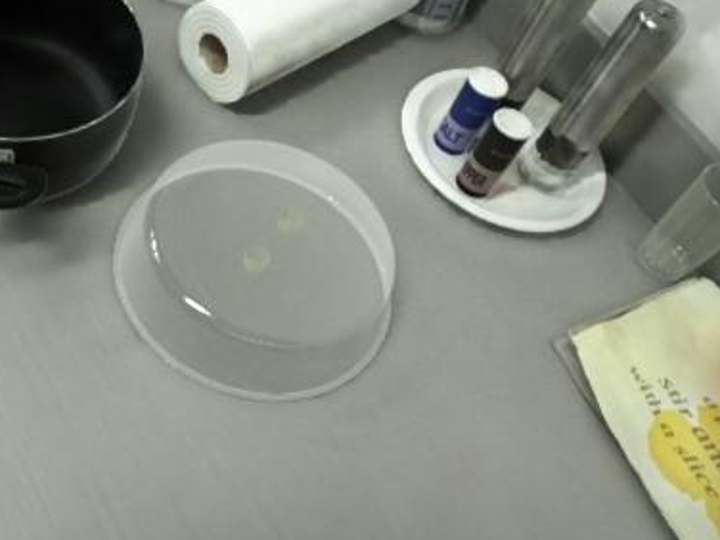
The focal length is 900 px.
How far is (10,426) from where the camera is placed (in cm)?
65.3

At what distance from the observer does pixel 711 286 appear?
3.240 feet

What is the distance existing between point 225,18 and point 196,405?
373 mm

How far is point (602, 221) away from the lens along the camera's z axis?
3.314 ft

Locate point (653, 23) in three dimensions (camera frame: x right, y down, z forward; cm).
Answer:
(24.6, -21.2, 84.6)

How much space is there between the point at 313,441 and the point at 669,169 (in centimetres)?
49.9

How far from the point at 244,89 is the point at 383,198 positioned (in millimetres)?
177

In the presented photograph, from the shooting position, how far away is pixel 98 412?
685 millimetres

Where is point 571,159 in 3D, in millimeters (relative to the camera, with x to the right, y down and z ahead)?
(206, -110, 969)

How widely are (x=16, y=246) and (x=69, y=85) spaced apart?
20.3 centimetres

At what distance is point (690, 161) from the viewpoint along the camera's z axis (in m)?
0.980

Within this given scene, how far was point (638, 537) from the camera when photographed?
0.798 metres

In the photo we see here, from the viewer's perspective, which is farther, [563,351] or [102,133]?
[563,351]

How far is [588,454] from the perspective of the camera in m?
0.829

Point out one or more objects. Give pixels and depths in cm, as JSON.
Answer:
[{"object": "black pot", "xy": [54, 113], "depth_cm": 83.7}, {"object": "clear drinking glass", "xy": [699, 232], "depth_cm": 92.2}, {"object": "clear plastic cover", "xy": [196, 247], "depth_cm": 73.2}]

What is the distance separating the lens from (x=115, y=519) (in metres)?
0.643
